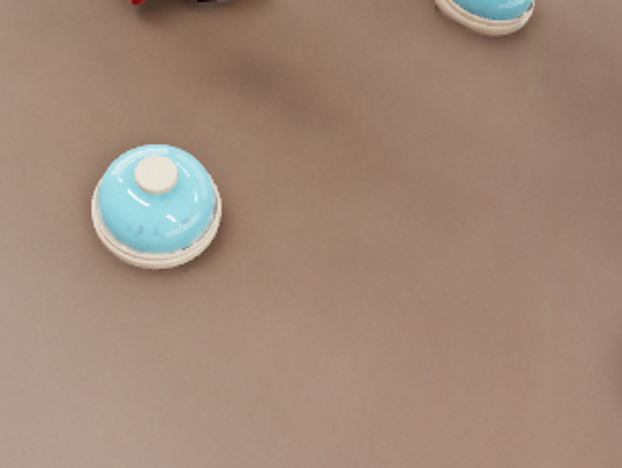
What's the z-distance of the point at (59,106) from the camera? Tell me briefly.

About 0.349 metres from the camera.

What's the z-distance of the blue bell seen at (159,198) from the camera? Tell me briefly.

About 0.297 metres from the camera.

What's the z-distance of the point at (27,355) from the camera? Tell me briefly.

About 0.283 metres from the camera.

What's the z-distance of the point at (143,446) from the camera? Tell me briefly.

About 0.277 metres from the camera.

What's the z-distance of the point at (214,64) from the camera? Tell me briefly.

About 0.385 metres from the camera.

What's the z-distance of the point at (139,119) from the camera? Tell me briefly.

About 0.356 metres from the camera.

